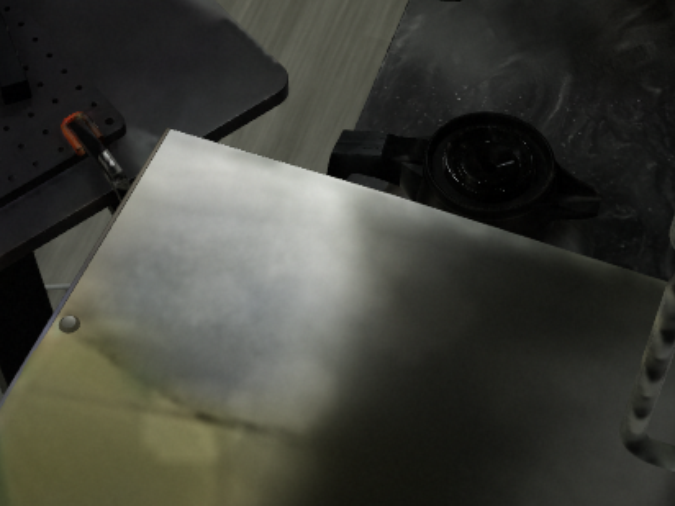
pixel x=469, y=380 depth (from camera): 0.567 meters.
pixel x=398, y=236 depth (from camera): 0.607 meters.
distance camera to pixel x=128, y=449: 0.551 meters.
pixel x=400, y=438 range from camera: 0.553 meters.
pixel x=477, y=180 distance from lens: 0.968 meters.
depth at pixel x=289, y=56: 2.371 meters.
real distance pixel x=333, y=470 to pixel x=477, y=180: 0.454 meters.
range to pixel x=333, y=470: 0.545 meters.
